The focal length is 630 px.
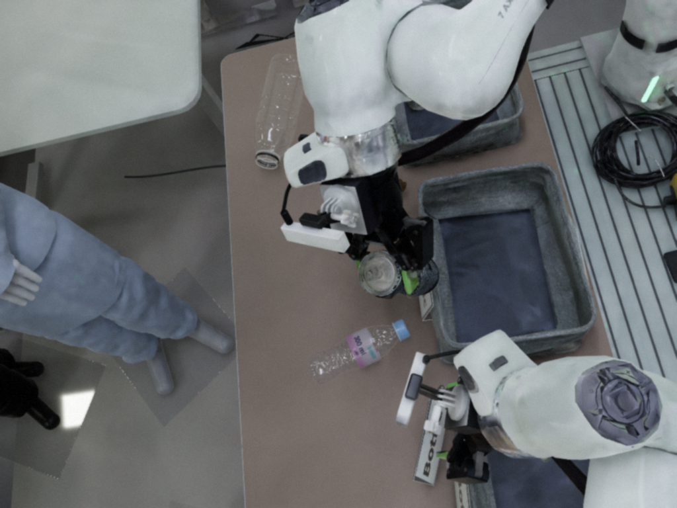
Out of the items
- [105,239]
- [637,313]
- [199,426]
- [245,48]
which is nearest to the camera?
[637,313]

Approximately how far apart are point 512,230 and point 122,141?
1.841 metres

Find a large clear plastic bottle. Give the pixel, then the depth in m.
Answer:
(279, 112), 1.157 m

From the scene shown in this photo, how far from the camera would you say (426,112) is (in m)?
1.160

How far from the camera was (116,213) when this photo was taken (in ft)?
7.635

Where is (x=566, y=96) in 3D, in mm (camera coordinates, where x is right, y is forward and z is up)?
(462, 1271, 319)

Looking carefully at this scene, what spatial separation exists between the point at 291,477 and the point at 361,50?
679mm

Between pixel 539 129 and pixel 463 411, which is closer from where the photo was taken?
pixel 463 411

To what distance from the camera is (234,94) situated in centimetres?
128.9

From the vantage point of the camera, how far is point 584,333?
885 mm

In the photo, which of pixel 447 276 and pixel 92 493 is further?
pixel 92 493

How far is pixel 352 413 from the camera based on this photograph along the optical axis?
39.51 inches

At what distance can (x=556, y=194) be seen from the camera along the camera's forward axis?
978 millimetres

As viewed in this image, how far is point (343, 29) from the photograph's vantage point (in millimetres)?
586

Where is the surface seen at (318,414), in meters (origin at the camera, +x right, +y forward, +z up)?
(-0.033, 1.016, -0.259)

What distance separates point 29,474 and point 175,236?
2.974 ft

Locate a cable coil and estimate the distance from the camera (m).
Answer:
(665, 124), 1.164 m

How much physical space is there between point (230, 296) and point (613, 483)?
5.437ft

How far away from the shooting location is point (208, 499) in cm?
187.5
